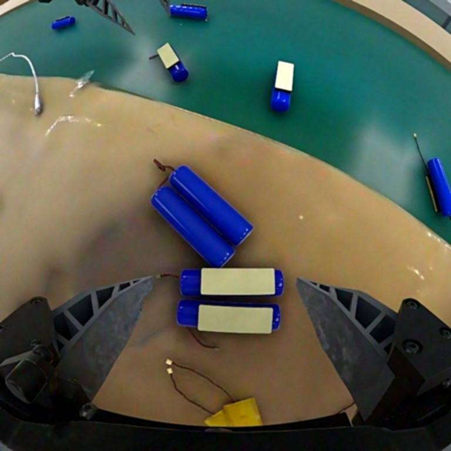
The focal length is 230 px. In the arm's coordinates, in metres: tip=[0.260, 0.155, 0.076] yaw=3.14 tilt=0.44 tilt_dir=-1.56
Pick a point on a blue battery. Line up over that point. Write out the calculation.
Blue battery: pixel (440, 185)
Spot straight below the gripper: (225, 281)
Offset right in the picture ≈ 0.227 m
Offset up in the picture ≈ 0.082 m
Picture right, in the arm's axes = (cos(yaw), sin(yaw)) = (cos(3.14), sin(3.14)) = (-1.000, 0.002)
Picture up, in the arm's axes = (-sin(yaw), cos(yaw)) = (-0.002, -1.000)
Move = offset right × picture right + offset up × picture up = 0.227 × (-1.000, 0.002) + 0.082 × (-0.002, -1.000) = (-0.227, -0.082) m
Target = tip + move = (0.260, 0.155) + (-0.227, -0.082) = (0.033, 0.073) m
Length of the move = √((-0.227)² + (-0.082)²) = 0.241 m
Lined up to begin with (within 0.02 m)? 0.241 ≥ 0.02, so no
